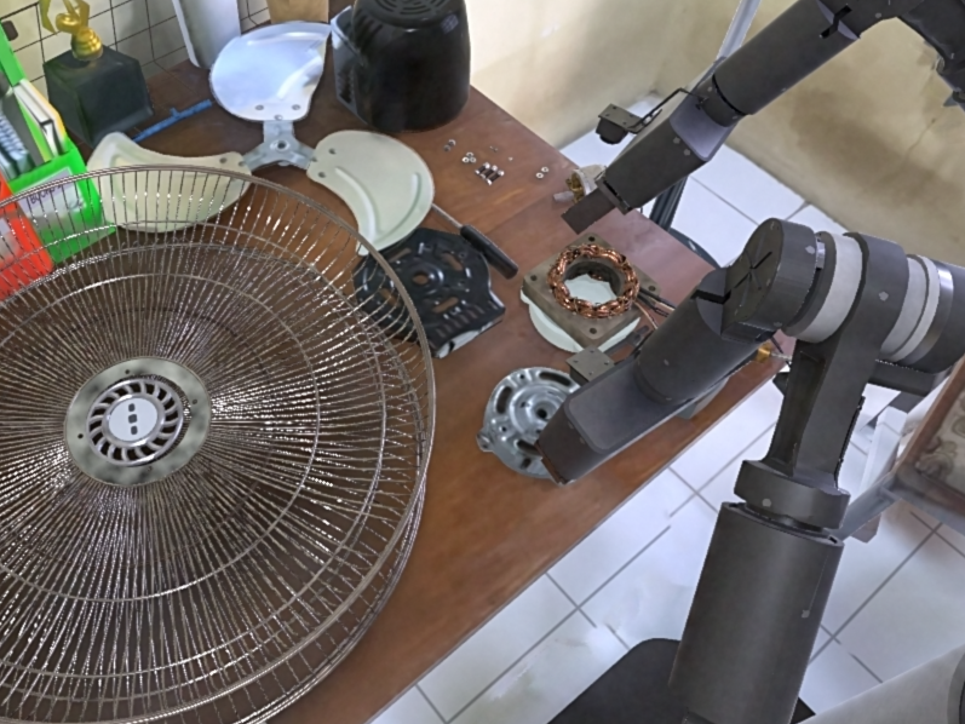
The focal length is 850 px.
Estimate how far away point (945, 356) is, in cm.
41.3
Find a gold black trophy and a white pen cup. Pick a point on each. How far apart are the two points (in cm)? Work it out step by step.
Gold black trophy: at (76, 91), depth ~ 95.5 cm
White pen cup: at (202, 36), depth ~ 103.9 cm
Difference across the image ~ 15.4 cm
Depth difference = 103.9 - 95.5 = 8.4 cm
Distance = sqrt(difference across the image**2 + depth difference**2) = sqrt(15.4**2 + 8.4**2) = 17.5 cm
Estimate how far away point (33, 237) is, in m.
0.85
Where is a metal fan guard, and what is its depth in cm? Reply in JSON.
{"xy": [315, 681], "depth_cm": 65.3}
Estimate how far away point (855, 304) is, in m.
0.41
